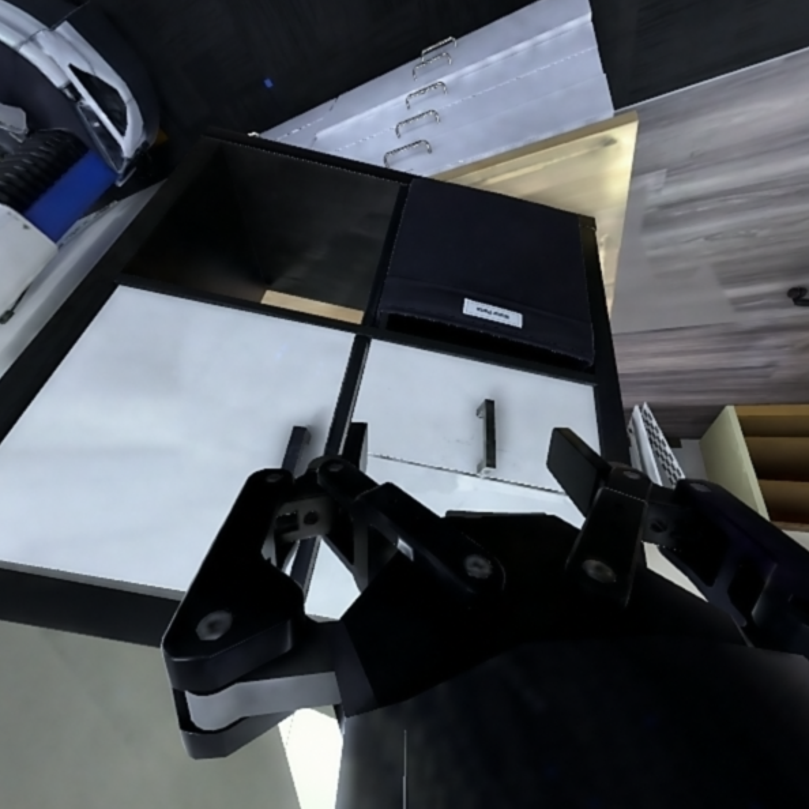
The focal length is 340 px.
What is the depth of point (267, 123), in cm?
143.1
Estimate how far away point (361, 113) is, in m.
1.003
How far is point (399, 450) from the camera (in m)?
0.415
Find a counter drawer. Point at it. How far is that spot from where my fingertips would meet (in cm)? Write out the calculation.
Where the fingertips would meet: pixel (455, 434), depth ≈ 17.2 cm
Counter drawer: pixel (432, 102), depth ≈ 87.5 cm
Forward = object depth - fingertip depth = 87.5 - 17.2 = 70.3 cm
Right of the fingertips ≈ 5.2 cm
Down from the fingertips ≈ -75.1 cm
Distance = √(forward² + right² + down²) = √(70.3² + 5.2² + (-75.1)²) = 103.0 cm
